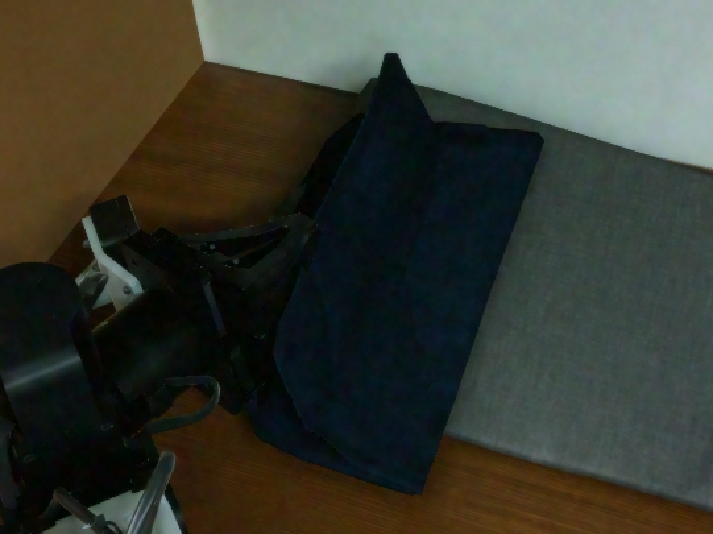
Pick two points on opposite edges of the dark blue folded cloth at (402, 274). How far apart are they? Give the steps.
True span ~ 11.5 cm
Edges: (305, 241), (486, 304)
Apparent span = sqrt((486 - 305)**2 + (304 - 241)**2) = 192 px
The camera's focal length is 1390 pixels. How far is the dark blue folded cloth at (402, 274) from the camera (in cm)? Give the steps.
Depth = focal length * true span / apparent span = 1390 * 11.5 / 192 = 83.3 cm
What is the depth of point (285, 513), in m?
0.749
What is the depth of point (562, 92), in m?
0.927
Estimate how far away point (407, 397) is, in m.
0.776
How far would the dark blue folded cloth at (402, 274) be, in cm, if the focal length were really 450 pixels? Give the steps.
Depth = focal length * true span / apparent span = 450 * 11.5 / 192 = 27.0 cm
